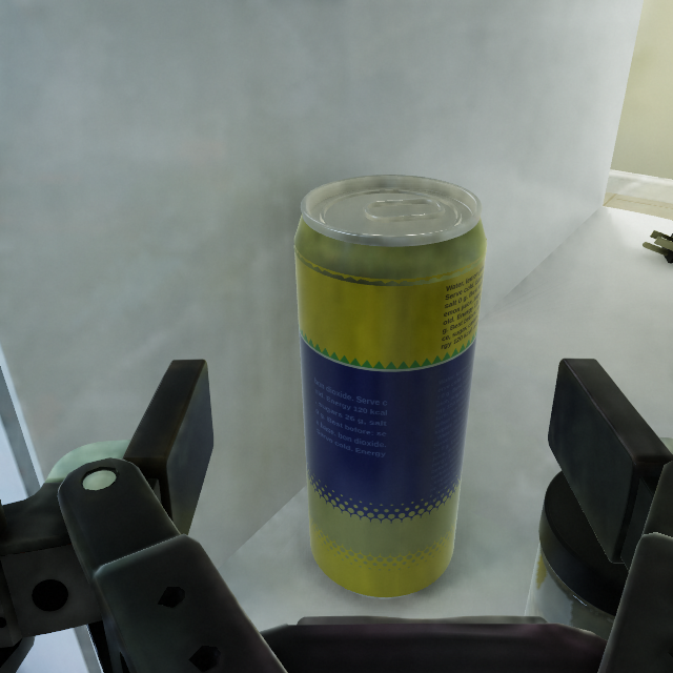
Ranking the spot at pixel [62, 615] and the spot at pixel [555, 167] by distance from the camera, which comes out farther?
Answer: The spot at pixel [555, 167].
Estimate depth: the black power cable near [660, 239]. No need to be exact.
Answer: 49 cm.
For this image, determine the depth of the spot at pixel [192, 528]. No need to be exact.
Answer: 24 cm.
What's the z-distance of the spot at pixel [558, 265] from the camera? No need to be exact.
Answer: 49 cm.
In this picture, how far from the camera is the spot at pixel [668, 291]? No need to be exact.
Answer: 45 cm.
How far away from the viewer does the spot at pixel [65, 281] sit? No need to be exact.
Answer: 17 cm.
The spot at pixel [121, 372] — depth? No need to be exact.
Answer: 19 cm.
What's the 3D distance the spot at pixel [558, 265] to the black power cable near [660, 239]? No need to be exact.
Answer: 8 cm.
